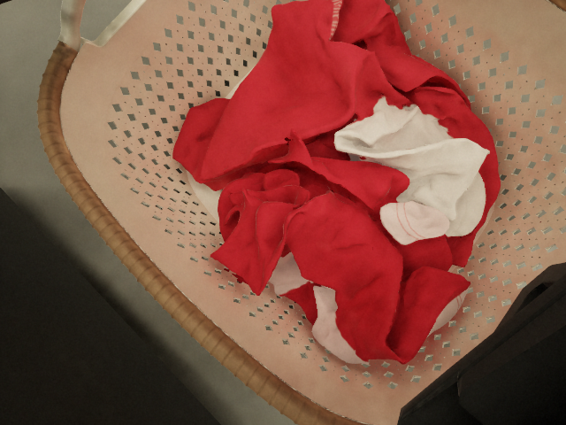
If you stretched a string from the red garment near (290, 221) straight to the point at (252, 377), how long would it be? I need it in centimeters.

8.5 cm

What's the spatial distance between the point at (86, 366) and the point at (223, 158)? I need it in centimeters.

About 16.7 cm apart.

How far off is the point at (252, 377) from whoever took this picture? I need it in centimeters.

I'd say 16.4 cm.

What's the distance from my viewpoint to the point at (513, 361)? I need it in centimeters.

The camera is 6.3 cm from the point at (513, 361).

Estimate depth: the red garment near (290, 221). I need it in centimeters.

It's 21.1 cm away.

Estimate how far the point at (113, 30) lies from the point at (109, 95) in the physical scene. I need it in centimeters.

Close to 4.0 cm.

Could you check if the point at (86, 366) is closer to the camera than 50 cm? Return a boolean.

true

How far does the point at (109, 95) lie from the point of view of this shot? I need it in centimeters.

I'd estimate 24.5 cm.

